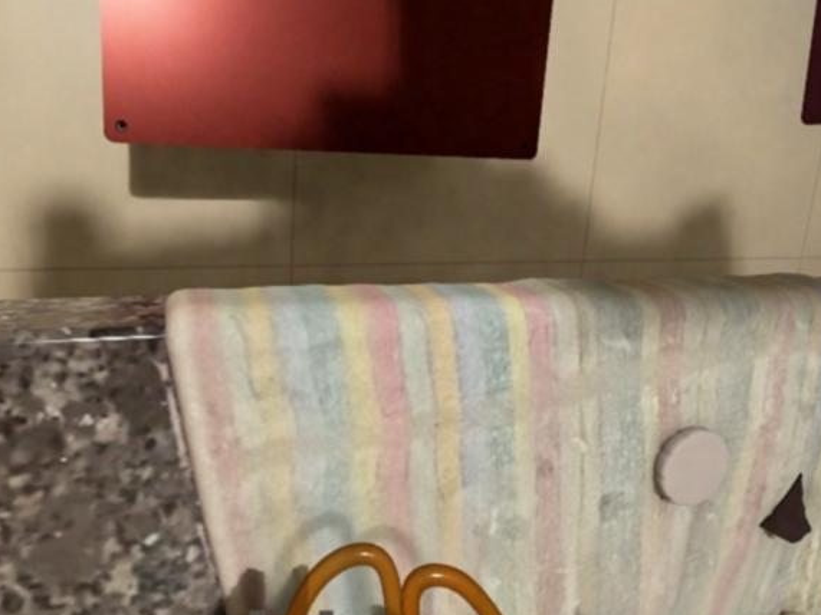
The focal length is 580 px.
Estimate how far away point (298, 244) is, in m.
1.004
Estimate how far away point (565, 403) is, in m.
0.202
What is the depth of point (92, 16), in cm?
85.3
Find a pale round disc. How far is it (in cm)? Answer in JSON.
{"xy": [690, 466], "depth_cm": 21.6}
